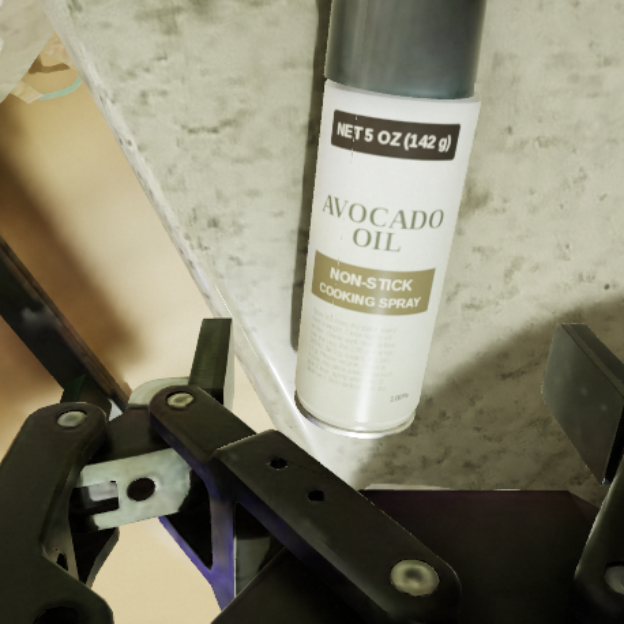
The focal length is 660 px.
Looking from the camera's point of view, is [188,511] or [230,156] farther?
[230,156]

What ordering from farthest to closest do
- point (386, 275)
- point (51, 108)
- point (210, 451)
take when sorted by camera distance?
point (51, 108)
point (386, 275)
point (210, 451)

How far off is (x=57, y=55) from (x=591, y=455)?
0.939m

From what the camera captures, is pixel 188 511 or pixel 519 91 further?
pixel 519 91

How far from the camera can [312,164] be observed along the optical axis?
255 mm

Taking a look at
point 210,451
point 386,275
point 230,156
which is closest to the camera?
point 210,451

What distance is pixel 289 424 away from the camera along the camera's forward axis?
305 millimetres

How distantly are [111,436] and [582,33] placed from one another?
225 millimetres

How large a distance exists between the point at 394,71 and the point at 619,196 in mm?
135

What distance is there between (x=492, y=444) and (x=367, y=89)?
0.646 ft

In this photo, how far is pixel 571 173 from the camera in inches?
10.67

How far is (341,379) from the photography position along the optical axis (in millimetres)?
241

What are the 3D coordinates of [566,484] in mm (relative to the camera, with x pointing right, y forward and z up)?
(131, 343, -90)

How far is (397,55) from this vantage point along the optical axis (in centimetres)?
19.1

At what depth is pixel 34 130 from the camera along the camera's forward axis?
1.039m

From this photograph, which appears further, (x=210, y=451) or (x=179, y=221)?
(x=179, y=221)

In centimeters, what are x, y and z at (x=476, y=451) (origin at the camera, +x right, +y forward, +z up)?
(8.1, 32.5, -6.9)

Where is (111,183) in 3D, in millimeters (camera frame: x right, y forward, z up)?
(-334, 1089, 212)

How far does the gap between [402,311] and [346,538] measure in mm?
153

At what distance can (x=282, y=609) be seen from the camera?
0.078 metres

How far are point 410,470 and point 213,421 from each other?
232 millimetres

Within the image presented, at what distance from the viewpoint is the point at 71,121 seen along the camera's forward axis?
3.418 ft

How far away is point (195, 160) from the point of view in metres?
0.248
